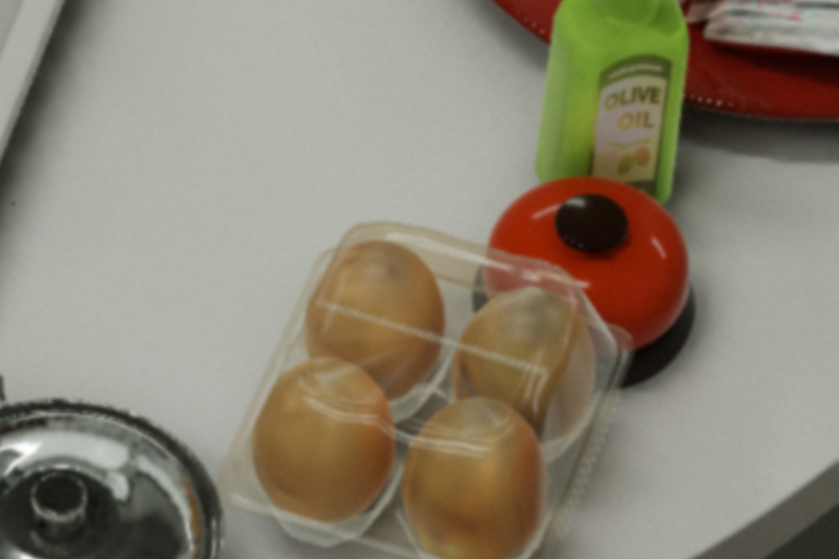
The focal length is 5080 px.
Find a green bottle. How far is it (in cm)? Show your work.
Location: (602, 92)
Endpoints: (551, 48), (686, 66)
Size in the image = sqrt((686 - 551)^2 + (66 - 48)^2) = 136 px
Physical size ≈ 4.3 cm
Distance from the camera = focal length * physical size / size in the image = 5080 * 4.3 / 136 = 160.6 cm
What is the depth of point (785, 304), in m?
1.641
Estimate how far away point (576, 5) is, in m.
1.605
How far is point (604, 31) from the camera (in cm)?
159.6
